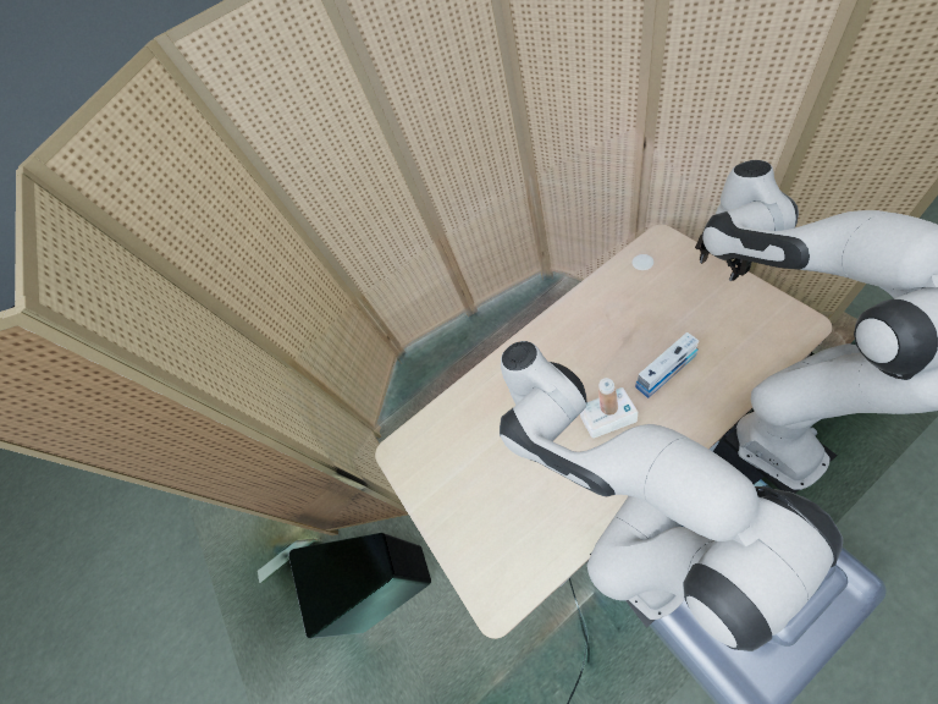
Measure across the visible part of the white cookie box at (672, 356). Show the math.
Real size ≈ 21.5 cm
Edge pixels: (641, 384), (694, 337)
Apparent size = √((694 - 641)² + (384 - 337)²) = 71 px
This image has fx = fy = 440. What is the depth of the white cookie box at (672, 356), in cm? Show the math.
Depth = focal length · real size / apparent size = 440 · 21.5 / 71 = 133.2 cm
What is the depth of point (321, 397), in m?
1.826
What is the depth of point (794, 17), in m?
1.139
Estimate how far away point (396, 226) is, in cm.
192.2
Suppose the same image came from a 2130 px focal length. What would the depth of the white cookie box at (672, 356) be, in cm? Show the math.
Depth = focal length · real size / apparent size = 2130 · 21.5 / 71 = 645.0 cm
